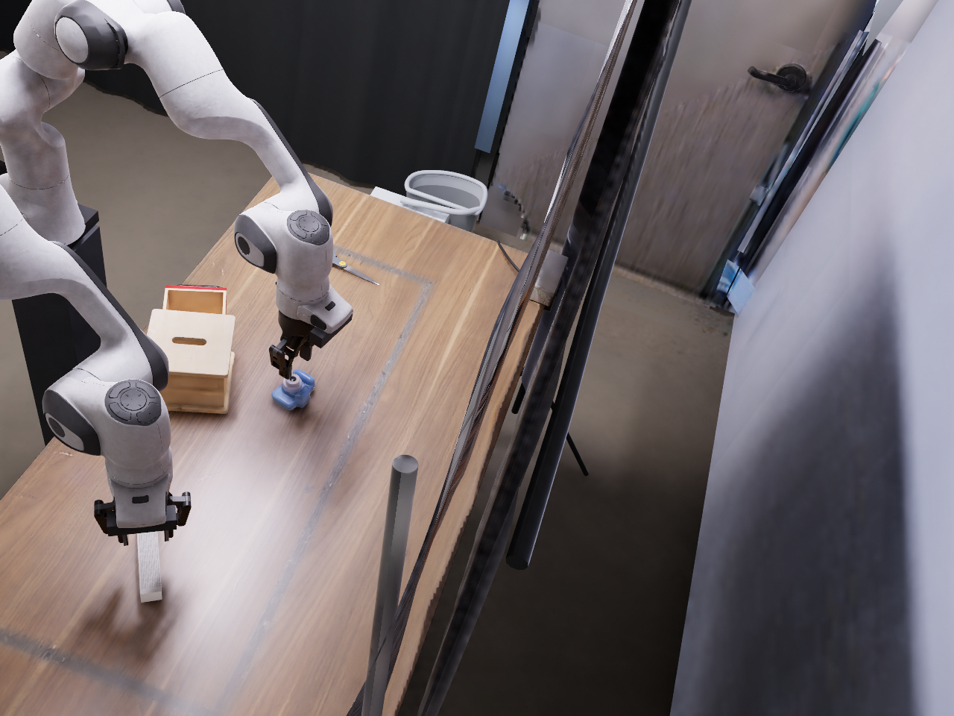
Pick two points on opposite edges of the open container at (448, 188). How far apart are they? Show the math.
Real span ≈ 28.9 cm
Edge pixels: (407, 178), (482, 210)
Span in the image = √((482 - 407)² + (210 - 178)²) = 82 px
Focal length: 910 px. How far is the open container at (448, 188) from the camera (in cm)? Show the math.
Distance from the camera = focal length × real span / span in the image = 910 × 28.9 / 82 = 320.7 cm
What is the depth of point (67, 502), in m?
1.516
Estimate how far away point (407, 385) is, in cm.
183.7
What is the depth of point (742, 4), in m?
2.773
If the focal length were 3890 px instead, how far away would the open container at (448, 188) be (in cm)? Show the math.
Distance from the camera = focal length × real span / span in the image = 3890 × 28.9 / 82 = 1371.0 cm
